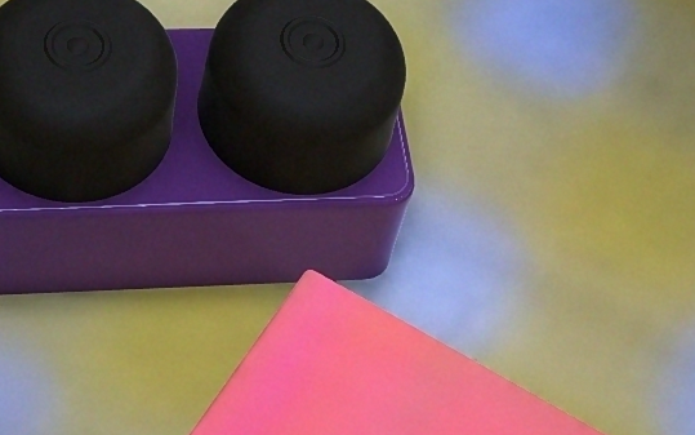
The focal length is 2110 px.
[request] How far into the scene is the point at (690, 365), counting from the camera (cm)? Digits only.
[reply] 31.8
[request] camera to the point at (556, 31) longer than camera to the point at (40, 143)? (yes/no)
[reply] Yes
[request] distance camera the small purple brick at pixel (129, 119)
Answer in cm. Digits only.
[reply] 28.1
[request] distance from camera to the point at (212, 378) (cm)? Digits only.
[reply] 30.3
